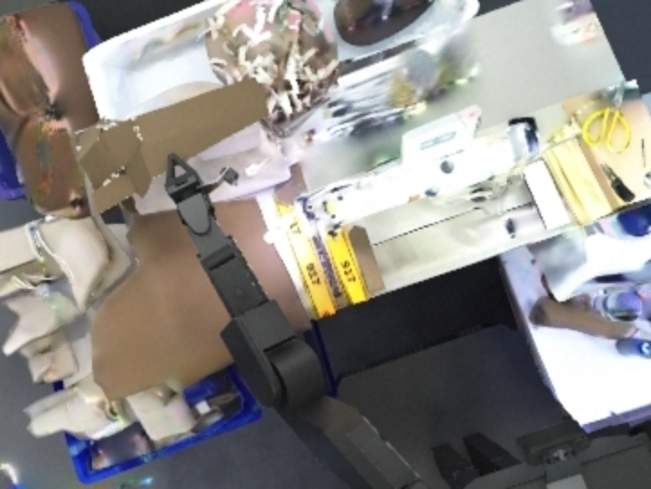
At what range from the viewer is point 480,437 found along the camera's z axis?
2148 mm

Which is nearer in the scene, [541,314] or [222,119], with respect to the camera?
[222,119]

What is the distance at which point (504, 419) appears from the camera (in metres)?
2.228

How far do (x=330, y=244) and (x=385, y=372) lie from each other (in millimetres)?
610

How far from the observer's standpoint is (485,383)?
2237 millimetres

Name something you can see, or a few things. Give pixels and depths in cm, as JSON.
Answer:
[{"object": "white sewing machine", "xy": [428, 150], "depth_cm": 156.6}, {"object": "light yellow block", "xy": [590, 197], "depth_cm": 176.5}]

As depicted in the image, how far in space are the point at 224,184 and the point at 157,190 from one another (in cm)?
16.1

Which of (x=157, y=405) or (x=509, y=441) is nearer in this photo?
(x=157, y=405)

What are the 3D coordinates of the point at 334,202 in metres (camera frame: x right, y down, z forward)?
(0.017, -0.086, 1.576)

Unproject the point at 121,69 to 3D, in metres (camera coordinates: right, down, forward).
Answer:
(-0.536, -0.461, 1.921)

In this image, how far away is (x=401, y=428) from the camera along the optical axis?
2220 mm

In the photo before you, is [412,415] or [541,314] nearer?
[541,314]

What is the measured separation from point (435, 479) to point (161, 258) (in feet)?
3.394

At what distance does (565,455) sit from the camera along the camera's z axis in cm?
112.7

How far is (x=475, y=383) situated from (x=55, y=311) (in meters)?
1.198

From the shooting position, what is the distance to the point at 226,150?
1716mm

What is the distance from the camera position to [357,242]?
69.87 inches

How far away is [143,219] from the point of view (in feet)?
5.801
